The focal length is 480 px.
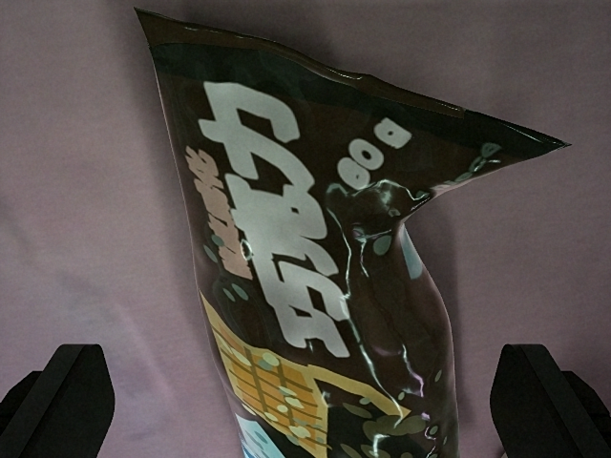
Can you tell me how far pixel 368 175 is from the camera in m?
0.11

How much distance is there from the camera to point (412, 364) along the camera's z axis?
134 millimetres

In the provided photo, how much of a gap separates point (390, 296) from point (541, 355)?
0.04 m

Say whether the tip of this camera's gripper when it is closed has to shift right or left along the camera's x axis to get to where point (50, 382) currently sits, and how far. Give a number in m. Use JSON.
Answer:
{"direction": "left", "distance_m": 0.047}

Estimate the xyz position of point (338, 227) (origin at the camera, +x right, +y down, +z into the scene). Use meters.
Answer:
(0.008, 0.000, 0.119)

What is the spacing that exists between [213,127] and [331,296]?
0.177 feet

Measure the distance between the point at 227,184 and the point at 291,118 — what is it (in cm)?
2.6

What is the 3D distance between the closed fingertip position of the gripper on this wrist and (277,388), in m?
0.05

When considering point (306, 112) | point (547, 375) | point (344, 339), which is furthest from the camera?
point (344, 339)

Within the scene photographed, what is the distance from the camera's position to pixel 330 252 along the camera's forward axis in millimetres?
124

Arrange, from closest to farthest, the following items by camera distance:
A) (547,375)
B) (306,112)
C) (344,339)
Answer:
(547,375) → (306,112) → (344,339)

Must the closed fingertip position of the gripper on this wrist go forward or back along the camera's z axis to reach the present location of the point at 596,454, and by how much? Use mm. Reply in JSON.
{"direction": "back", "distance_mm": 35}

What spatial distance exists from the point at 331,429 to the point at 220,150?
97 mm

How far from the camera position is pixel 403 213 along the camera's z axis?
0.383ft

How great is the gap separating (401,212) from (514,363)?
42 mm

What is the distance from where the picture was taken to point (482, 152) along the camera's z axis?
3.81 inches

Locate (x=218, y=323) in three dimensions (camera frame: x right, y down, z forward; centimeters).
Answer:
(-2.8, 3.1, 15.3)

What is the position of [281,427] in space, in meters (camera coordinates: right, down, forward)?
(-0.009, 0.070, 0.167)

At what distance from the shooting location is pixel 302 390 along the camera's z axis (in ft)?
0.48

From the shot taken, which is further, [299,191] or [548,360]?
[299,191]

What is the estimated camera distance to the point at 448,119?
3.73 inches

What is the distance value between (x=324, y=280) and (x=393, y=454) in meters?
0.07

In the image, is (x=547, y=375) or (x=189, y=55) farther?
(x=189, y=55)

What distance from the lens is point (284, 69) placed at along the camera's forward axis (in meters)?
0.10

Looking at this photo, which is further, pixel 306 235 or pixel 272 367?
pixel 272 367

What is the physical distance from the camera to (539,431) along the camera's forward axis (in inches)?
3.36

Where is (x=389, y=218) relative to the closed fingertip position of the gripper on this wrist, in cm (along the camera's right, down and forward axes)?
(2.2, -3.2, 0.8)
